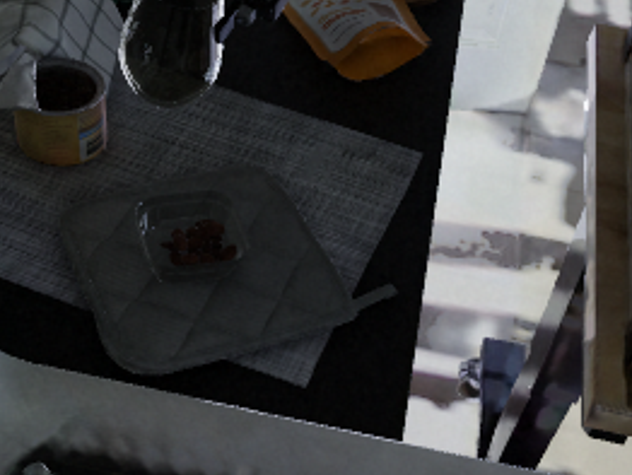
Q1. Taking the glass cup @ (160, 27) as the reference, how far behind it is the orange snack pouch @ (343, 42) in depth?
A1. about 22.2 cm

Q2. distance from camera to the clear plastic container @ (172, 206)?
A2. about 93.8 cm

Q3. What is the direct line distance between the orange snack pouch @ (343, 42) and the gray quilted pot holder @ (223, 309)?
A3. about 38.5 cm

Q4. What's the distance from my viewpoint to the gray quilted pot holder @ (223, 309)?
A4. about 88.8 cm

